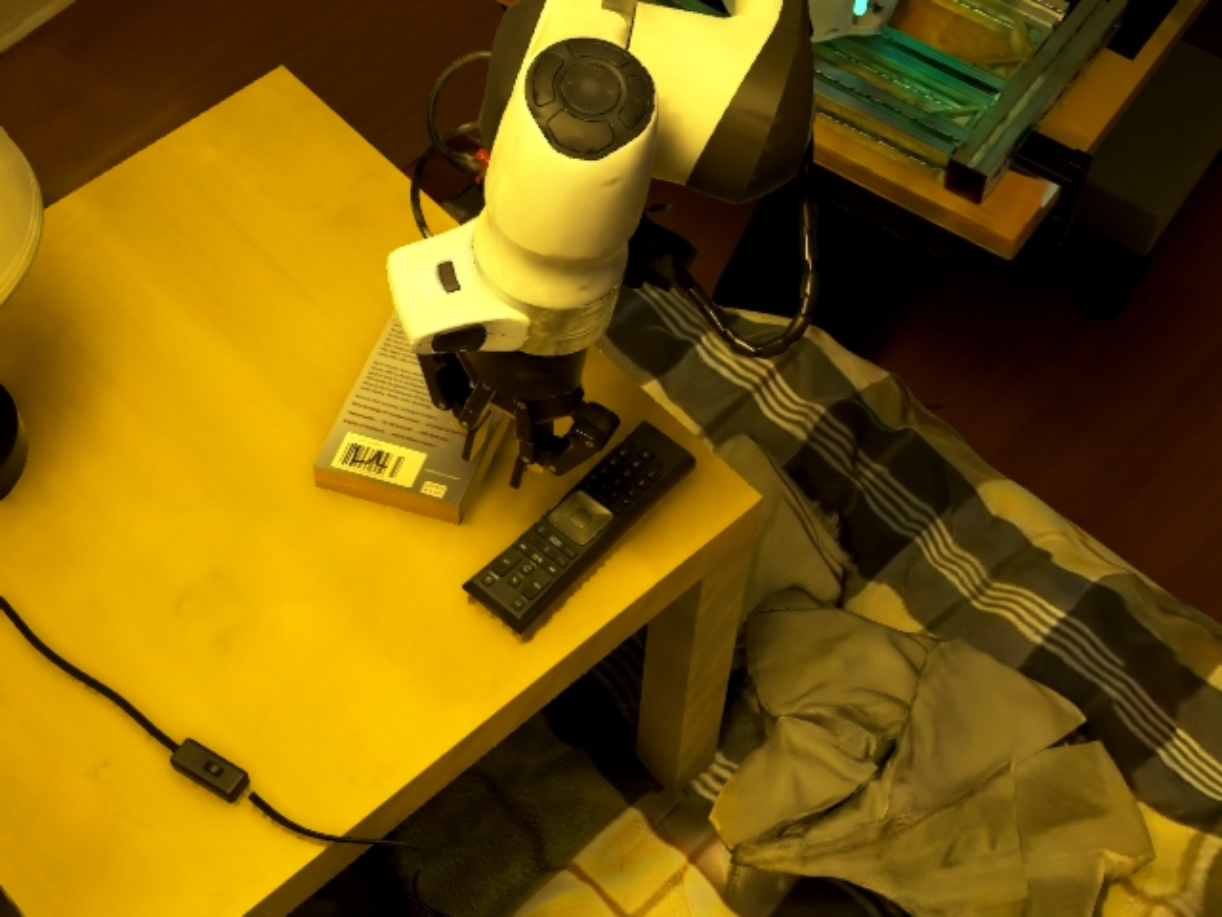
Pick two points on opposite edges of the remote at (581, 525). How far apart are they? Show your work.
True size ≈ 4.8 cm
Opposite edges: (557, 500), (606, 551)
Size in the image = √((606 - 557)² + (551 - 500)²) = 71 px
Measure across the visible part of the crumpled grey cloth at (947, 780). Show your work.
True size ≈ 33.3 cm
Opposite edges: (765, 728), (1151, 838)
Size in the image = √((1151 - 765)² + (838 - 728)²) = 401 px
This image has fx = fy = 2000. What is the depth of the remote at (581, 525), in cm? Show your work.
Depth = focal length × true size / size in the image = 2000 × 4.8 / 71 = 135.2 cm
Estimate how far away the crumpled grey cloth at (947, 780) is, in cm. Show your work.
Depth = focal length × true size / size in the image = 2000 × 33.3 / 401 = 166.1 cm
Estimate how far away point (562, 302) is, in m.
1.100
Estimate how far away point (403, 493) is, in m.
1.360
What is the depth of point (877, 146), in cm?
184.3
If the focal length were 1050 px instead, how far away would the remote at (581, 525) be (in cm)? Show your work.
Depth = focal length × true size / size in the image = 1050 × 4.8 / 71 = 71.0 cm
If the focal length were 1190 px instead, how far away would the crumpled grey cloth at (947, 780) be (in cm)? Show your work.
Depth = focal length × true size / size in the image = 1190 × 33.3 / 401 = 98.8 cm
